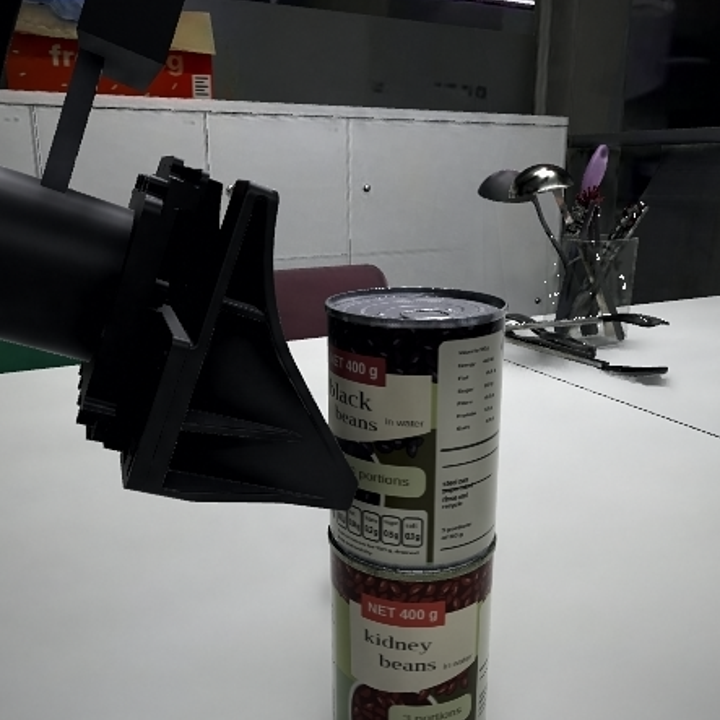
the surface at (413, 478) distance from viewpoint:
29 cm.
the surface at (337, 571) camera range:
32 cm.
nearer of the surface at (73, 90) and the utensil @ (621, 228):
The surface at (73, 90).
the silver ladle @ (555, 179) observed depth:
98 cm.
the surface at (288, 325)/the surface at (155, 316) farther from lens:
The surface at (288, 325).
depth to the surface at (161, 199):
23 cm.
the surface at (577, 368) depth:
102 cm.
